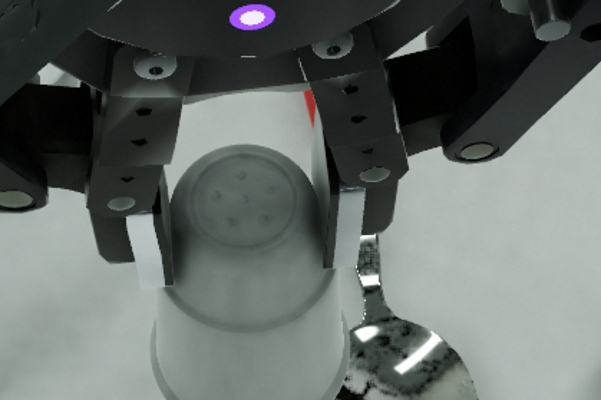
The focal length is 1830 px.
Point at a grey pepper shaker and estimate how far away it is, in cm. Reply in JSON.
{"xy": [267, 318], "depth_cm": 35.9}
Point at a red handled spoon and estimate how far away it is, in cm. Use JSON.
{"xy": [420, 382], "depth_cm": 47.8}
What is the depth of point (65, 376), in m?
0.48
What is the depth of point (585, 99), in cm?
52.0
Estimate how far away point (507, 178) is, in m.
0.51
